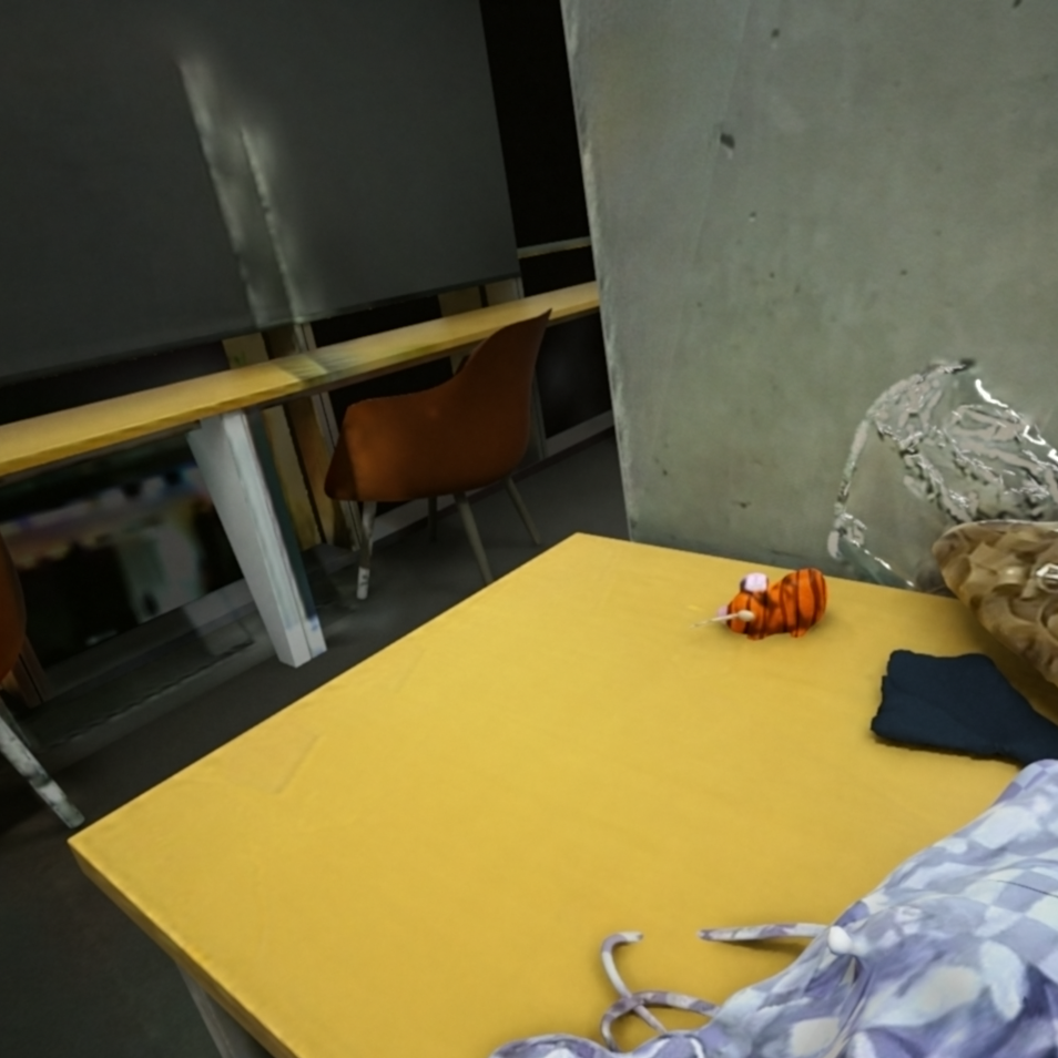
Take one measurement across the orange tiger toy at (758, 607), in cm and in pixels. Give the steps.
Actual size ≈ 4.6 cm
Endpoints: (756, 573), (761, 639)
Size in pixels = √((761 − 756)² + (639 − 573)²) = 66 px
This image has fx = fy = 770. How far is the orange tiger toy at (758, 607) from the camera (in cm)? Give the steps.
Depth = focal length × actual size / size in pixels = 770 × 4.6 / 66 = 53.7 cm
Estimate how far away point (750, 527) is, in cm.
63.8
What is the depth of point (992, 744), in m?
0.390
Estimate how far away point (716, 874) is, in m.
0.346
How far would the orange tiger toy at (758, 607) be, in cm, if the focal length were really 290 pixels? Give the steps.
Depth = focal length × actual size / size in pixels = 290 × 4.6 / 66 = 20.2 cm
